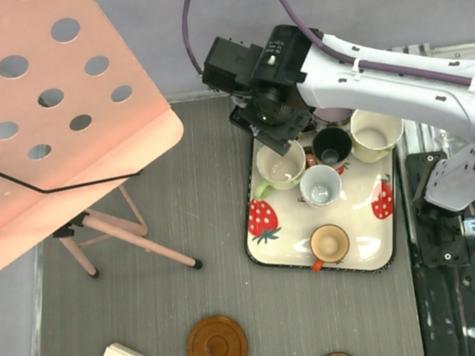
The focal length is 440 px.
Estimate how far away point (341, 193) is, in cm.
80.3
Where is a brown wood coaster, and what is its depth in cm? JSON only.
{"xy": [210, 344], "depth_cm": 78.3}
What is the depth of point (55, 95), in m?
0.937
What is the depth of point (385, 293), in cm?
75.9
